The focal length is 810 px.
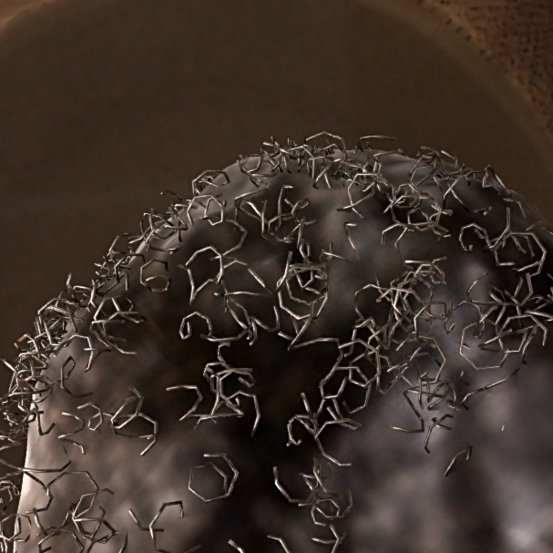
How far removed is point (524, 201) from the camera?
0.310 feet

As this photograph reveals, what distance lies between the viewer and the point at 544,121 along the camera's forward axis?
0.187 m

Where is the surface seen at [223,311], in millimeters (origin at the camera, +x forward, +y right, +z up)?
(87, -5, -4)

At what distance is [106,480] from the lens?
0.273 feet

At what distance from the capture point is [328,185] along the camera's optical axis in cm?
8.9

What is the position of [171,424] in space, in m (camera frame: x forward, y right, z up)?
(0.082, -0.010, -0.015)

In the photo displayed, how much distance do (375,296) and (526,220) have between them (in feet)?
0.063

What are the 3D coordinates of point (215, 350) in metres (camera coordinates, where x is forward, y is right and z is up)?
(0.087, -0.006, -0.008)

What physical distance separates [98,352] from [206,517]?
22mm

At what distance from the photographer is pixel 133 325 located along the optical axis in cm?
8.7

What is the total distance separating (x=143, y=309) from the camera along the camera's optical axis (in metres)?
0.089

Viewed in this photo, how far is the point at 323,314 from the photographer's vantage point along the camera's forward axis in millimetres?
87

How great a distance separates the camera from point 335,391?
8.4 centimetres

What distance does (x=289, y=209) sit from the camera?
0.293ft
